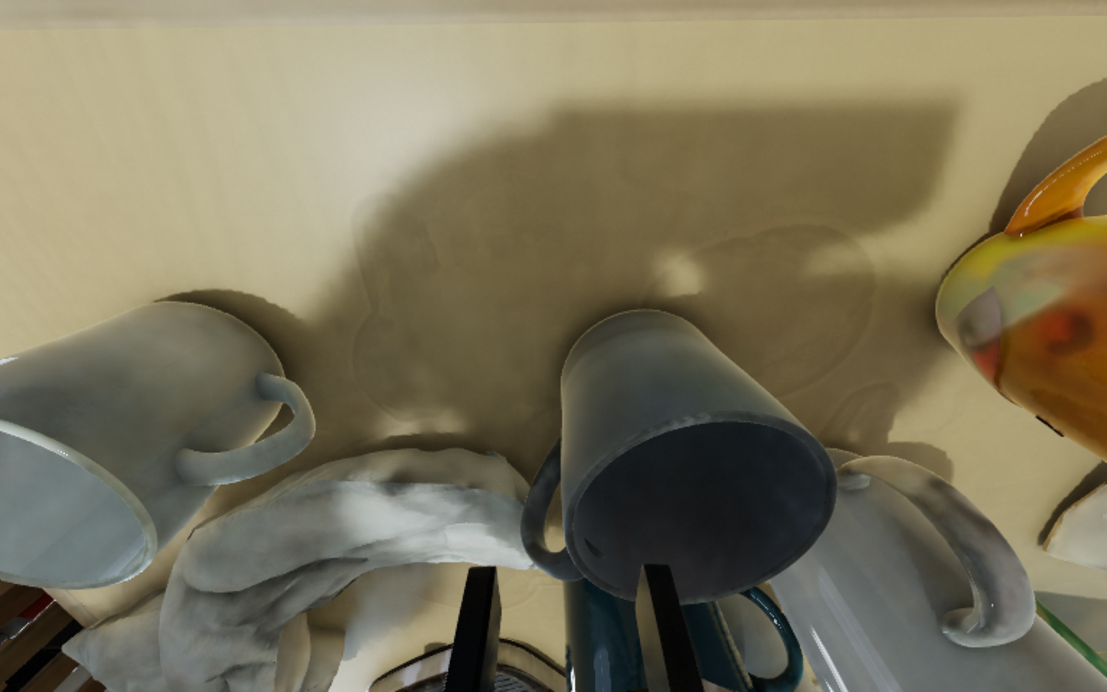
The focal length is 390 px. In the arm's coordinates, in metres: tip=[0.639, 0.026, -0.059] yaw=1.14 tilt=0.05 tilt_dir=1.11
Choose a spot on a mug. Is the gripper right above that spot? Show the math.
Mug: pixel (90, 410)
Going straight down, the gripper lands at: (564, 523)
Gap right in the picture ≈ -0.139 m
Gap up in the picture ≈ 0.036 m
Picture right, in the arm's axes = (cos(yaw), sin(yaw)) = (cos(1.14), sin(1.14)) = (0.418, 0.909)
Picture up, in the arm's axes = (-sin(yaw), cos(yaw)) = (-0.909, 0.418)
Move = gap right · picture right + gap up · picture up = -0.139 · (0.418, 0.909) + 0.036 · (-0.909, 0.418) = (-0.091, -0.111) m
New position = tip + move = (0.639, 0.026) + (-0.091, -0.111) = (0.548, -0.085) m
Length of the move = √((-0.091)² + (-0.111)²) = 0.144 m
Lined up (within 0.02 m)? 0.144 ≥ 0.02, so no
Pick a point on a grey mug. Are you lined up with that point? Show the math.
Grey mug: pixel (640, 438)
Going straight down, the gripper lands at: (564, 523)
Gap right in the picture ≈ 0.020 m
Gap up in the picture ≈ 0.035 m
Picture right, in the arm's axes = (cos(yaw), sin(yaw)) = (cos(1.14), sin(1.14)) = (0.418, 0.909)
Picture up, in the arm's axes = (-sin(yaw), cos(yaw)) = (-0.909, 0.418)
Move = gap right · picture right + gap up · picture up = 0.020 · (0.418, 0.909) + 0.035 · (-0.909, 0.418) = (-0.023, 0.033) m
New position = tip + move = (0.639, 0.026) + (-0.023, 0.033) = (0.616, 0.059) m
Length of the move = √((-0.023)² + 0.033²) = 0.040 m
Lined up (within 0.02 m)? 0.040 ≥ 0.02, so no
